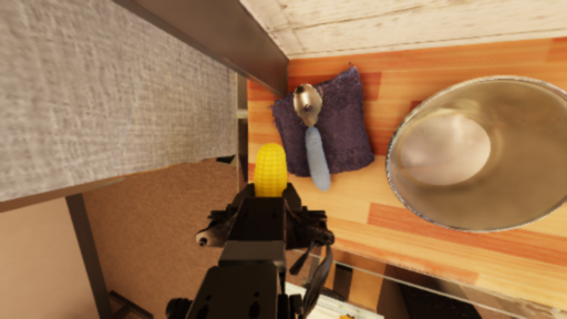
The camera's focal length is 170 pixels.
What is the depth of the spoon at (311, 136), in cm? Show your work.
Actual size ≈ 12.1 cm
Edges: (305, 84), (317, 187)
Apparent size = √((317 - 305)² + (187 - 84)²) = 104 px
Distance from the camera = focal length × actual size / apparent size = 170 × 12.1 / 104 = 19.8 cm
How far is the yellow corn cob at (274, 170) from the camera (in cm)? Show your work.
Actual size ≈ 3.0 cm
Edges: (254, 170), (286, 170)
Apparent size = 286 - 254 = 32 px
Distance from the camera = focal length × actual size / apparent size = 170 × 3.0 / 32 = 15.9 cm
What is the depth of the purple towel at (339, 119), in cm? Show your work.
Actual size ≈ 10.3 cm
Edges: (333, 78), (348, 171)
Apparent size = √((348 - 333)² + (171 - 78)²) = 94 px
Distance from the camera = focal length × actual size / apparent size = 170 × 10.3 / 94 = 18.6 cm
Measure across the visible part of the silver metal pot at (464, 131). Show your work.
Actual size ≈ 12.0 cm
Edges: (476, 78), (476, 232)
Apparent size = 232 - 78 = 154 px
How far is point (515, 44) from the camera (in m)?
0.138
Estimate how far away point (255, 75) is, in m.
0.134
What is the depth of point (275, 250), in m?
0.071
